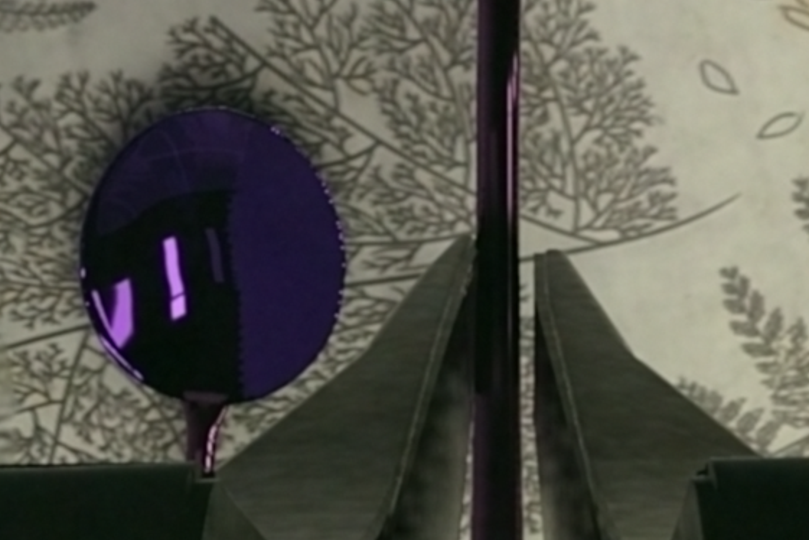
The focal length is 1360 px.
remaining stroke from the gripper tips to the dark purple spoon at (218, 246): 3 cm
lateral gap from the gripper to the dark purple spoon at (218, 246): 4 cm to the left
